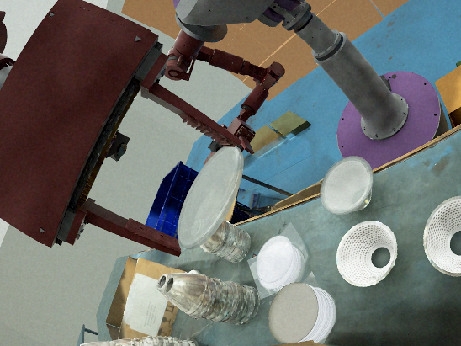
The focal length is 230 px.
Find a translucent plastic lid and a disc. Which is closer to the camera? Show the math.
Translucent plastic lid: pixel (203, 221), depth ≈ 15.0 cm
Disc: pixel (296, 316), depth ≈ 23.6 cm
Compare the depths: 15.0 < 23.6
Closer to the camera: translucent plastic lid
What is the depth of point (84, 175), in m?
0.136
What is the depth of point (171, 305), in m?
0.580
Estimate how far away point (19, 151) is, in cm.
11.4
